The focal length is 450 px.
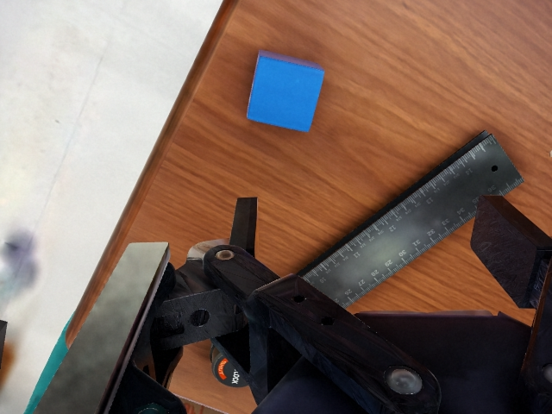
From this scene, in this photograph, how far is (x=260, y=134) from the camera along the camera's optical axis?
241mm

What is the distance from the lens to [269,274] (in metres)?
0.11

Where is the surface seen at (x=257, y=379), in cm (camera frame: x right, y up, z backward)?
(-0.4, -4.0, -10.4)

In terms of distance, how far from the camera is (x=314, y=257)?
0.899 ft

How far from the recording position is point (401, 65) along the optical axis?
8.99 inches

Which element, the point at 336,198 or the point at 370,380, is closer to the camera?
the point at 370,380

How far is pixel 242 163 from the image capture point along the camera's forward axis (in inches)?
9.73

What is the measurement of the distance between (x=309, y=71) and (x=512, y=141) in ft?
0.42

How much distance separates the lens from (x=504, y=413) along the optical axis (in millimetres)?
74

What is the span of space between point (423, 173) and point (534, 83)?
0.07 meters

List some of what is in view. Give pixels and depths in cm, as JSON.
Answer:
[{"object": "blue block", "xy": [284, 83], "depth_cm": 20.1}, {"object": "angle ruler", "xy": [345, 285], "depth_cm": 27.1}]

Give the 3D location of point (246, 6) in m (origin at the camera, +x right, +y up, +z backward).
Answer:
(-0.014, 0.095, -0.214)

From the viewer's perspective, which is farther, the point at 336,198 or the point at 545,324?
the point at 336,198

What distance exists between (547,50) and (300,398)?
23.0 centimetres

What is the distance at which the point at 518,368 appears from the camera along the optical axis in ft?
0.27

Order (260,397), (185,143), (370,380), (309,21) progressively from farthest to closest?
1. (185,143)
2. (309,21)
3. (260,397)
4. (370,380)

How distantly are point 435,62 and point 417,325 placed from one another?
17.4cm

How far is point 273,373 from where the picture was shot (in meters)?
0.10
